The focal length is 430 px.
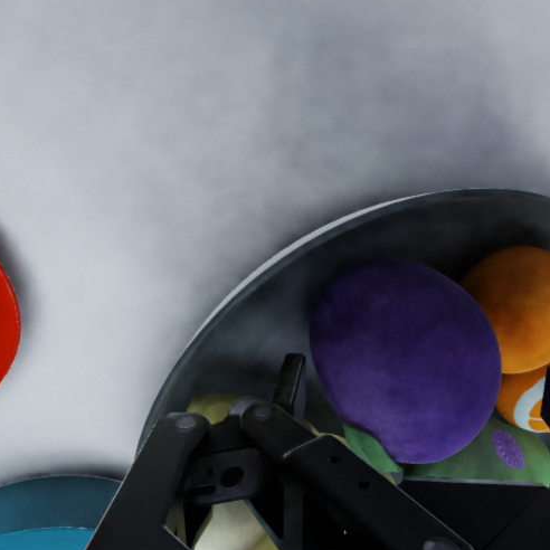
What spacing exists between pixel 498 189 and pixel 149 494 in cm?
13.5

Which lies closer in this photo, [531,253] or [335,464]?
[335,464]

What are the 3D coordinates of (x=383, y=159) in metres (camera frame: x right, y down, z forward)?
(0.044, -0.046, 0.167)

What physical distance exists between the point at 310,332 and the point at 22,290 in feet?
0.34

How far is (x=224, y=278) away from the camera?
174 millimetres

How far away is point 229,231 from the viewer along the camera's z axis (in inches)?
6.55

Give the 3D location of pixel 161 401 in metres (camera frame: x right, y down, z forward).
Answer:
(-0.036, 0.042, 0.145)

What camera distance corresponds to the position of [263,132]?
15.4 centimetres

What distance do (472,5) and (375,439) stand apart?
0.16 meters

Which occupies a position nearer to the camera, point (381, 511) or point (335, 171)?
point (381, 511)

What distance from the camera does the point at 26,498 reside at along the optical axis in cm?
18.0

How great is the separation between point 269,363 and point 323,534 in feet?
0.32

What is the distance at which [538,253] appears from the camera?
0.17 metres

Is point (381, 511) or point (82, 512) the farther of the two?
point (82, 512)

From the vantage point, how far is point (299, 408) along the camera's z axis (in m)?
0.14

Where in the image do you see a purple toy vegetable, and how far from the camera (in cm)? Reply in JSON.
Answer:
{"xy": [388, 395], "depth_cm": 13.8}

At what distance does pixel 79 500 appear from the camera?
18.3cm

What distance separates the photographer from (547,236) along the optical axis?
181 millimetres
